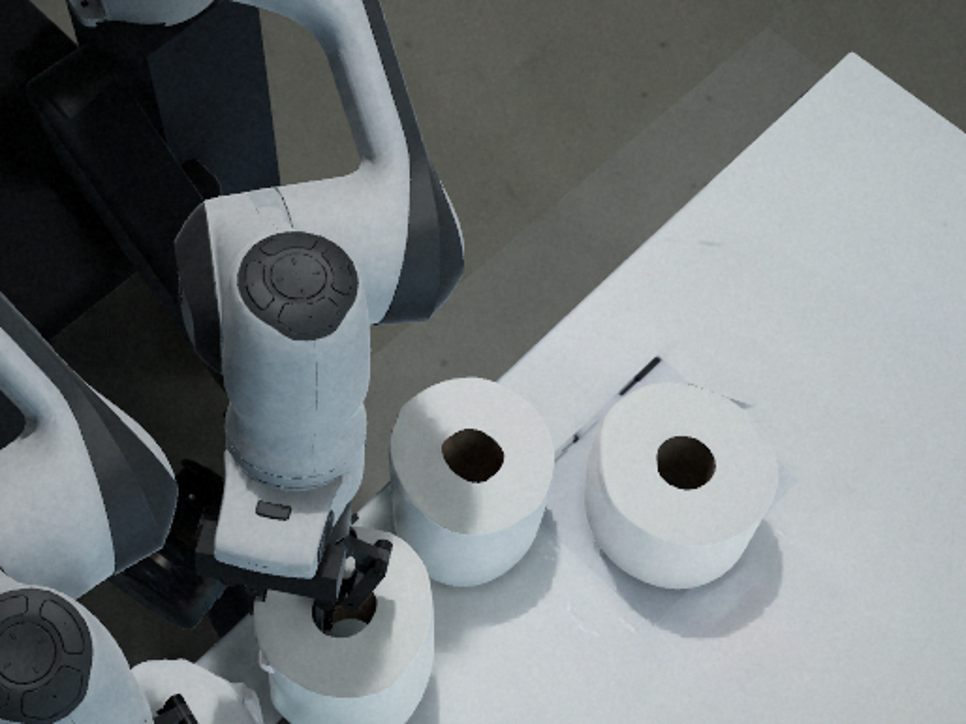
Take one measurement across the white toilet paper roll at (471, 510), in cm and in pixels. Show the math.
Actual size ≈ 16.3 cm
Endpoints: (471, 378), (471, 586)
Size in the image = 586 - 378 = 208 px
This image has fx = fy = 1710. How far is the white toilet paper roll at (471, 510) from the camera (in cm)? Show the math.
Depth = focal length · actual size / size in the image = 1710 · 16.3 / 208 = 134.0 cm
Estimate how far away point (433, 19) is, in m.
2.490
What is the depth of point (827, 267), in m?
1.459
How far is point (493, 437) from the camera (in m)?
1.287
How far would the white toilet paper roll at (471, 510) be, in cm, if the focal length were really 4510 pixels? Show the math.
Depth = focal length · actual size / size in the image = 4510 · 16.3 / 208 = 353.4 cm
